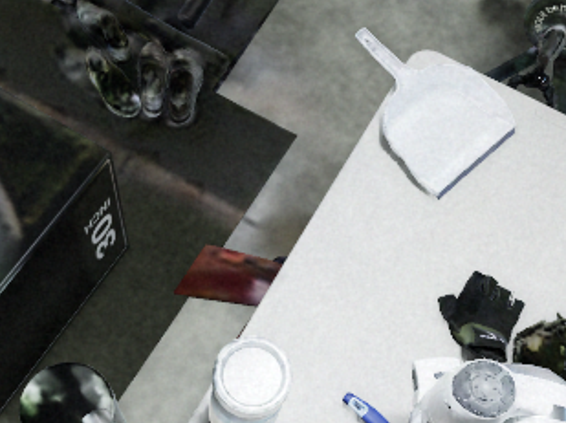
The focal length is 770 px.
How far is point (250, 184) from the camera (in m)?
2.369
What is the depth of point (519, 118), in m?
1.474
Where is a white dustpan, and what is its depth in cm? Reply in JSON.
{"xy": [435, 108], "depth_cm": 146.3}
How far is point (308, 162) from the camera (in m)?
2.425
